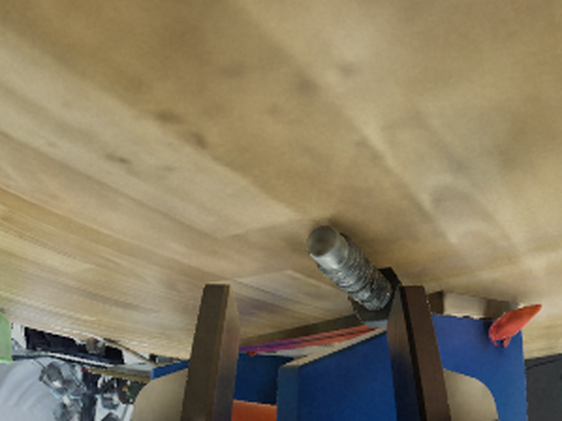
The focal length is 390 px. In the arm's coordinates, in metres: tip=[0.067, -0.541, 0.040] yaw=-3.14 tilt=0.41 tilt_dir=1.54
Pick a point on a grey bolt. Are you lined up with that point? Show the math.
Grey bolt: at (374, 307)
Where the gripper would land: (314, 249)
Gap right in the image ~ 0.019 m
Gap up in the image ~ -0.016 m
Image right, in the arm's axes = (cos(yaw), sin(yaw)) = (cos(-3.14), sin(-3.14)) = (-1.000, -0.002)
Image up, in the arm's axes = (-sin(yaw), cos(yaw)) = (0.002, -1.000)
Move = gap right * image right + gap up * image up = 0.019 * (-1.000, -0.002) + (-0.016) * (0.002, -1.000) = (-0.019, 0.016) m
Goal = tip + move = (0.067, -0.541) + (-0.019, 0.016) = (0.048, -0.525) m
Distance to move = sqrt((-0.019)**2 + 0.016**2) = 0.025 m
Lined up (within 0.02 m)? 0.025 >= 0.02, so no
